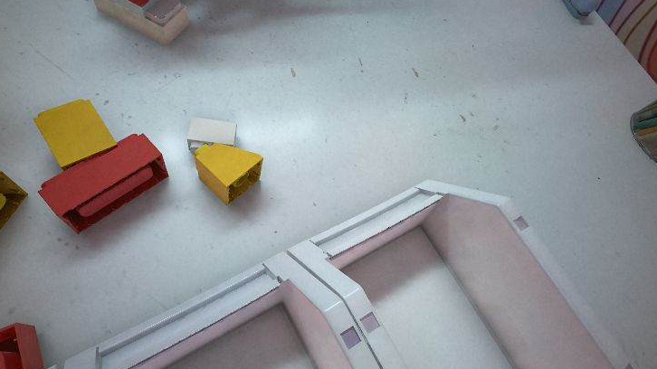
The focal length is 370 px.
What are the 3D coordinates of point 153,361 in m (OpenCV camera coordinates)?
(-0.086, 0.087, 0.179)

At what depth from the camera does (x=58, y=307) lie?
0.205m

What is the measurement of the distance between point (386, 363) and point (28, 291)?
200mm

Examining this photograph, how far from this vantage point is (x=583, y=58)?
0.441 metres

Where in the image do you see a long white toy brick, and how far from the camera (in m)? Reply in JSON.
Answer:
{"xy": [166, 29], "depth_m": 0.290}

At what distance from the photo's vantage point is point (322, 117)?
308mm

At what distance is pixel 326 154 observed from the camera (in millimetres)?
293

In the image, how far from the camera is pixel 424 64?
14.47 inches

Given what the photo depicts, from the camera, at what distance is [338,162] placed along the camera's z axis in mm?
293

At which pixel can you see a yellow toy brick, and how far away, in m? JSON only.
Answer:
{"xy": [226, 182], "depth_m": 0.228}

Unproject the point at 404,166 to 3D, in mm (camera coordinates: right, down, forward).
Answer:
(64, -15, 307)

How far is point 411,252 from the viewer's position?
0.891ft

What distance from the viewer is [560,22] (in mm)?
464

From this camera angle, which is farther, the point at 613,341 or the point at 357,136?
the point at 357,136

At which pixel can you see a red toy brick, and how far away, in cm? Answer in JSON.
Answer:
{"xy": [93, 188], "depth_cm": 20.7}

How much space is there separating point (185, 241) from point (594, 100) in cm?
44.6

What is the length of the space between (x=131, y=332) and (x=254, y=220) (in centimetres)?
10.0

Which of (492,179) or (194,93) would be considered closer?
(194,93)

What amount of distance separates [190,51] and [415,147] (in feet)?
0.680

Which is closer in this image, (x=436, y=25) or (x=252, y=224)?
(x=252, y=224)
